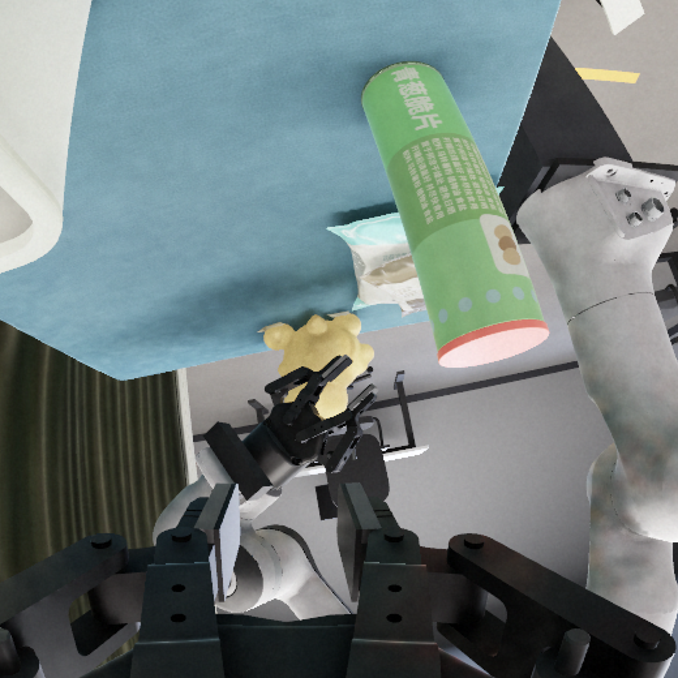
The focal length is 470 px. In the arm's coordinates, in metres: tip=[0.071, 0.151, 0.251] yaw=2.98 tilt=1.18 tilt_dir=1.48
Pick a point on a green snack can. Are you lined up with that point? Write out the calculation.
Green snack can: pixel (425, 134)
Where the gripper would land if lowered vertically: (217, 4)
Error right in the image ≈ 0.116 m
Error up in the image ≈ -0.057 m
Image right, in the arm's axes = (cos(yaw), sin(yaw)) = (cos(2.98), sin(2.98)) = (-0.987, 0.161)
Image up, in the arm's axes = (-sin(yaw), cos(yaw)) = (-0.161, -0.987)
Move = error right × image right + error up × image up = 0.116 × (-0.987, 0.161) + (-0.057) × (-0.161, -0.987) = (-0.105, 0.075) m
Goal = tip + move = (0.071, 0.151) + (-0.105, 0.075) = (-0.034, 0.226) m
Length of the move = √((-0.105)² + 0.075²) = 0.129 m
Lined up (within 0.02 m)? 0.129 ≥ 0.02, so no
